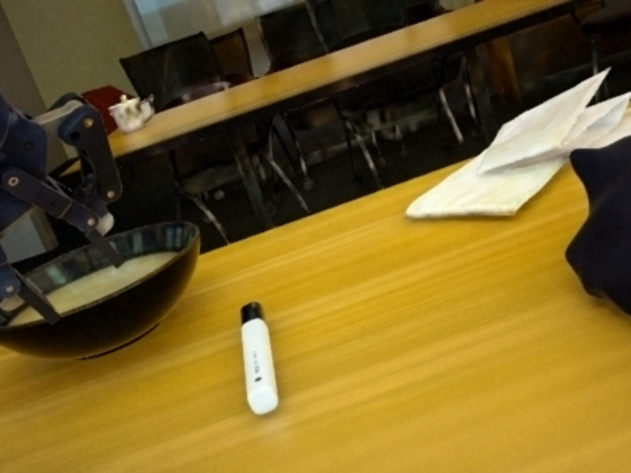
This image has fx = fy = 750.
Q1. The paper towel at <551, 139> is how far from the white marker at <257, 360>? Use cm. Round it. Write numbers in words.
A1. thirty-six centimetres

Q2. The spot at <371, 234> is how far from the spot at <19, 414>? Use cm. Round it. Write numbers in words.
A2. thirty-three centimetres

Q3. The spot at <359, 72> is how far from the spot at <218, 354>? Use cm. Round it. Write numbers in words.
A3. one hundred thirty-five centimetres

Q4. The spot at <317, 226> is how far from the spot at <522, 247>? Use cm. Round it. Write numbers in words.
A4. twenty-seven centimetres

Q5. For this image, determine the depth of the white marker at <257, 360>. Use cm. Round it. Write numbers in words.
A5. forty-seven centimetres

Q6. Does the spot at <522, 247> or the paper towel at <551, 139> sit farther from the camera?
A6. the paper towel at <551, 139>

Q7. Looking at this photo, what's the depth of the spot at <521, 206>? Use cm. Round it. Write numbers in words.
A7. sixty-three centimetres

